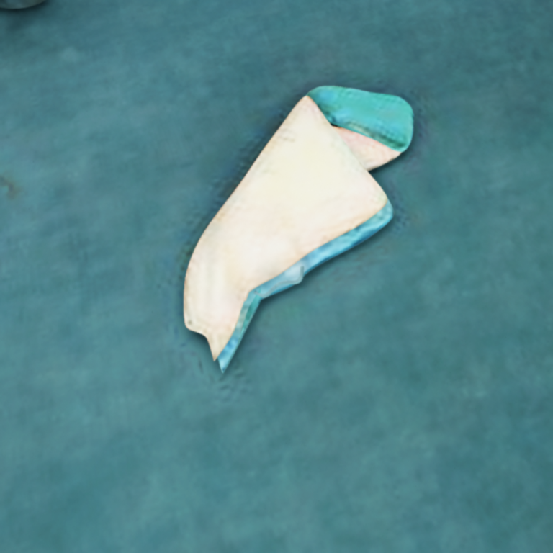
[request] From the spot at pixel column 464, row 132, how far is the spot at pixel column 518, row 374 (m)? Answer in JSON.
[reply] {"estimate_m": 0.15}
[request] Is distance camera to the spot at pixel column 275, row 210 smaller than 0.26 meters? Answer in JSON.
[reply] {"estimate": false}
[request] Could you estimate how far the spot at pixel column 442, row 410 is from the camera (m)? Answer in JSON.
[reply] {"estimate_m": 0.34}
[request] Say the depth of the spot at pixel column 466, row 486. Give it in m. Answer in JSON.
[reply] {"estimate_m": 0.32}
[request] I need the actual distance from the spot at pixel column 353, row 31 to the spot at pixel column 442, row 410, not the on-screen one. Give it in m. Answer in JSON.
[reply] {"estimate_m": 0.26}
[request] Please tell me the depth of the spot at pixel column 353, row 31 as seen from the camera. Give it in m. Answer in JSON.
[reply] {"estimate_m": 0.44}
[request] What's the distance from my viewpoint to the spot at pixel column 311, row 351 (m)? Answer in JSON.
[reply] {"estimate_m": 0.35}
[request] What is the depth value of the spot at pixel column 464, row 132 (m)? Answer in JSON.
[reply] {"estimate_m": 0.41}
